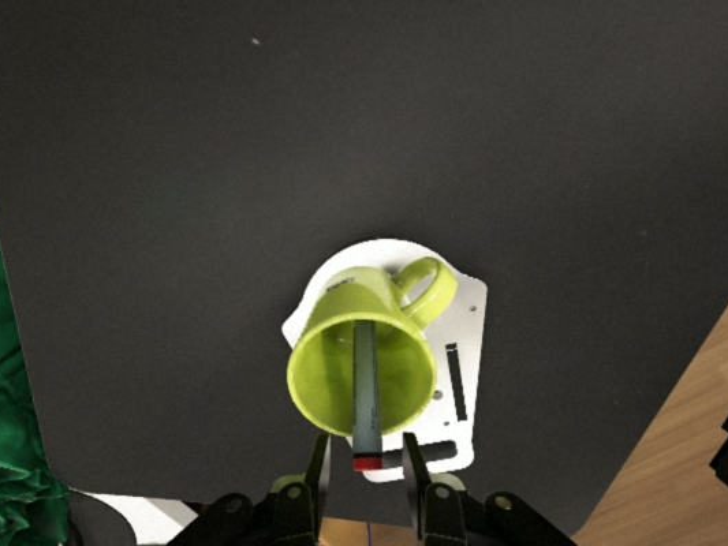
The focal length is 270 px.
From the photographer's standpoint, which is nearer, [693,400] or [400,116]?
[400,116]

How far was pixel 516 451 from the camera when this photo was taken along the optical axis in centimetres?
32.6

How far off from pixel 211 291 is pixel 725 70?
46.1 cm

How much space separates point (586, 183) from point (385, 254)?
18.3cm

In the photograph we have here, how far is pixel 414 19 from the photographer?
0.198 m

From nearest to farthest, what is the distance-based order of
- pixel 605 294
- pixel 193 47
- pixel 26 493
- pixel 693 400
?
pixel 193 47, pixel 605 294, pixel 26 493, pixel 693 400

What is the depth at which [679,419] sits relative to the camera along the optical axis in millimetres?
1211

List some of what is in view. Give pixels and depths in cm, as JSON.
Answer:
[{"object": "marker", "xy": [364, 370], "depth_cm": 17.1}]

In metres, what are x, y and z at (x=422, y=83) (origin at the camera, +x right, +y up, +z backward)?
(0.045, 0.146, -0.210)

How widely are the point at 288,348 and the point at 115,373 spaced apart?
0.614 ft

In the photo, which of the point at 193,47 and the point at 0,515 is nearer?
the point at 193,47

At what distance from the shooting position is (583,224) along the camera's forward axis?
9.62 inches

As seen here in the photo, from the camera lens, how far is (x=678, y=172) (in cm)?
23.2

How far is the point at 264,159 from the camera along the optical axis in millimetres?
225

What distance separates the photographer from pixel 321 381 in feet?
0.625

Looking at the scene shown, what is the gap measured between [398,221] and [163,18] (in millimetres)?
229

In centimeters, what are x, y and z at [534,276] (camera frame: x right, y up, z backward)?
(16.2, -0.4, -25.9)

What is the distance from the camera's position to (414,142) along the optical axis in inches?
8.77
